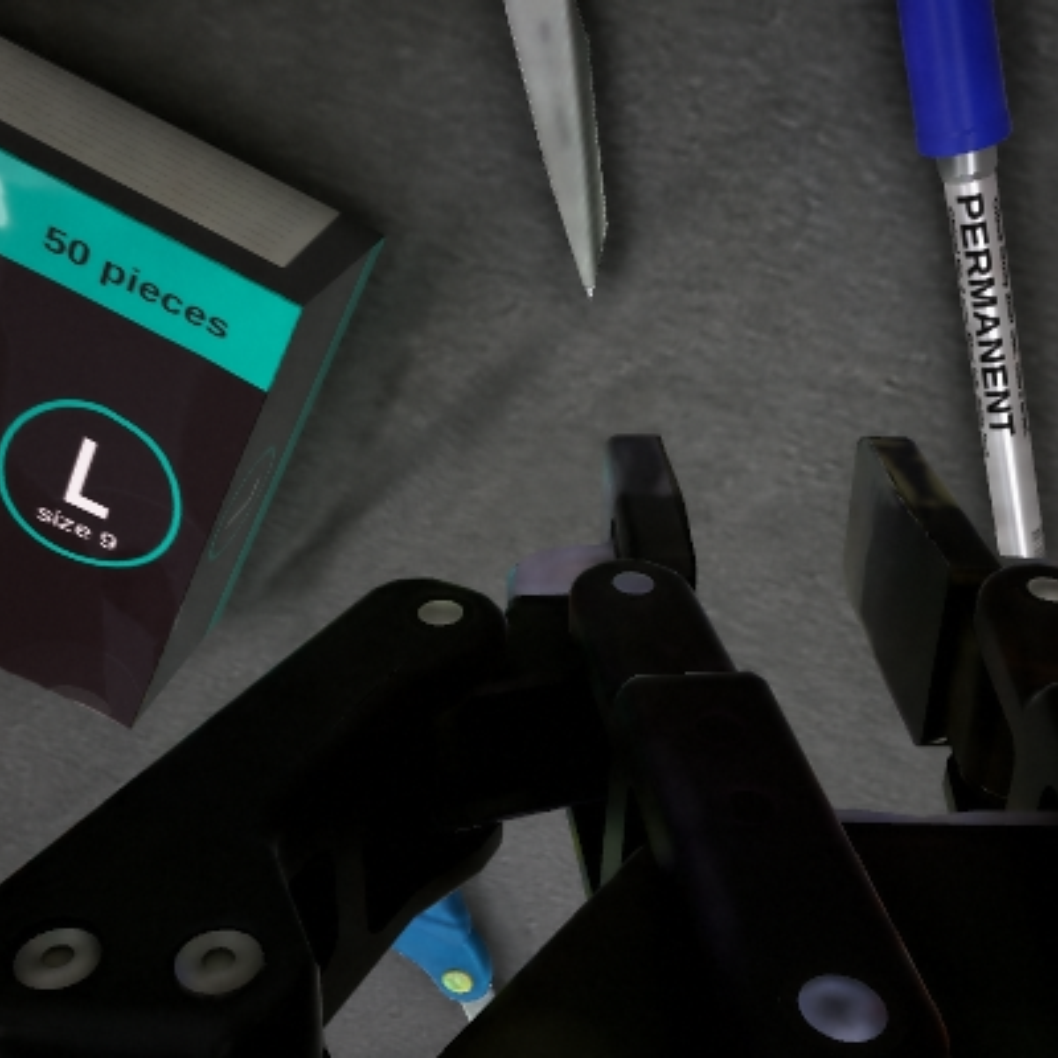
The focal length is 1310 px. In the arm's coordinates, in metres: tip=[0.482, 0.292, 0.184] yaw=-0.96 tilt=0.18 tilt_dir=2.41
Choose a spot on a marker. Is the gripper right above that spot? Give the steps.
Marker: at (1001, 413)
Spot straight below the gripper: (769, 199)
Error right in the picture ≈ 0.058 m
Error up in the picture ≈ -0.042 m
Picture right, in the arm's axes = (cos(yaw), sin(yaw)) = (cos(-0.96), sin(-0.96)) = (0.574, -0.819)
Picture up, in the arm's axes = (-sin(yaw), cos(yaw)) = (0.819, 0.574)
Move = error right × picture right + error up × picture up = 0.058 × (0.574, -0.819) + (-0.042) × (0.819, 0.574) = (-0.001, -0.072) m
New position = tip + move = (0.482, 0.292) + (-0.001, -0.072) = (0.481, 0.220) m
Length of the move = √((-0.001)² + (-0.072)²) = 0.072 m
Lined up (within 0.02 m)? 0.072 ≥ 0.02, so no
